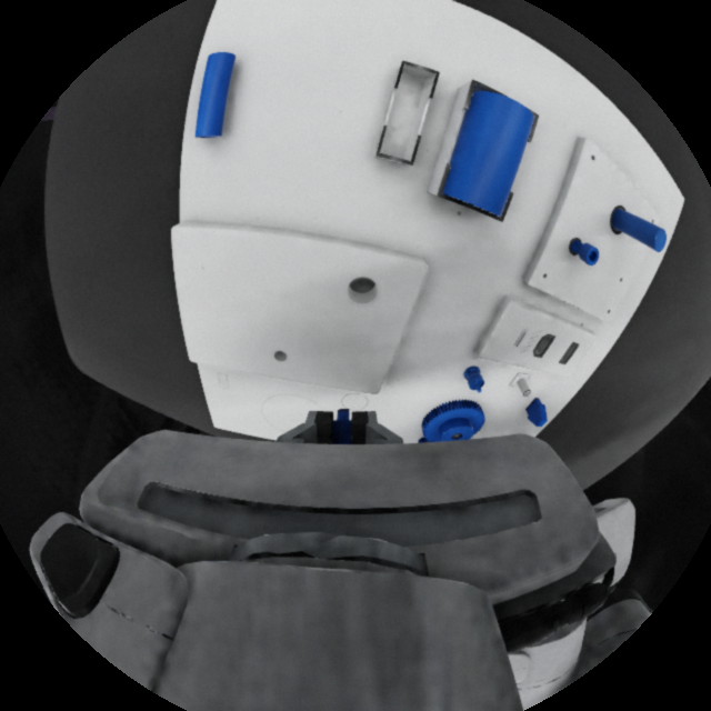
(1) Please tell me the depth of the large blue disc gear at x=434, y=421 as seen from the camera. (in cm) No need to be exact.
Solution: It's 24 centimetres away.
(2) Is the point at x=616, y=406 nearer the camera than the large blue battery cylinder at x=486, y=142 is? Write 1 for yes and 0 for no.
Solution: 0
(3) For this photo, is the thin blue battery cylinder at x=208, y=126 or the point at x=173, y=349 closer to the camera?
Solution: The thin blue battery cylinder at x=208, y=126 is closest.
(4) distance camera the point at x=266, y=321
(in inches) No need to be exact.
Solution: 6 inches.
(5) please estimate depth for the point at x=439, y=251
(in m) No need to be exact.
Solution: It's 0.15 metres away.
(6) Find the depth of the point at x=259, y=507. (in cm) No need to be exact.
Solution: Maybe 8 centimetres.
